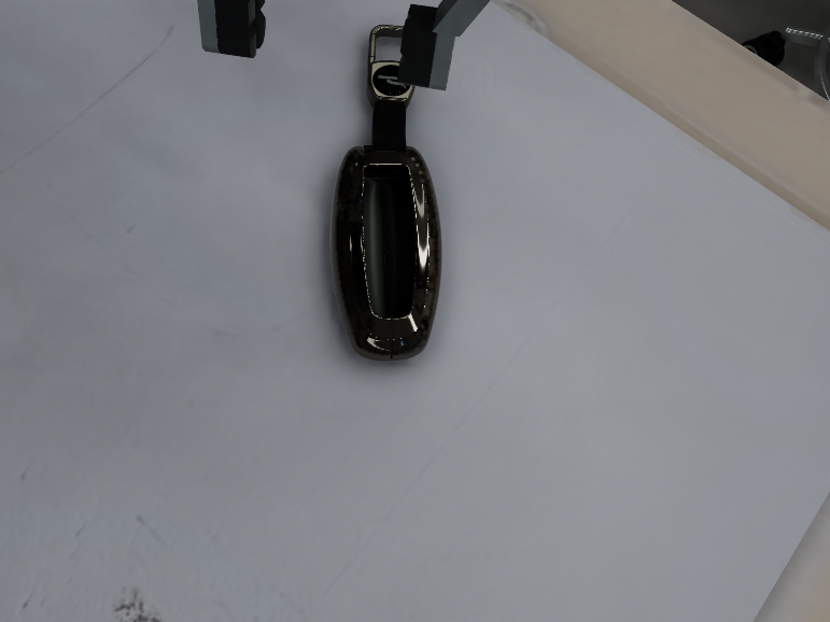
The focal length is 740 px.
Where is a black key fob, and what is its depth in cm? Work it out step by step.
Pixel: (397, 207)
Edges: (333, 193), (435, 193)
Span in the image = 435 − 333 = 102 px
Actual span ≈ 4.0 cm
Depth = focal length × actual span / span in the image = 740 × 4.0 / 102 = 29.0 cm
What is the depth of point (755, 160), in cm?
34.7
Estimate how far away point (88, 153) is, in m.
0.300
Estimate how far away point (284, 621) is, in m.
0.243
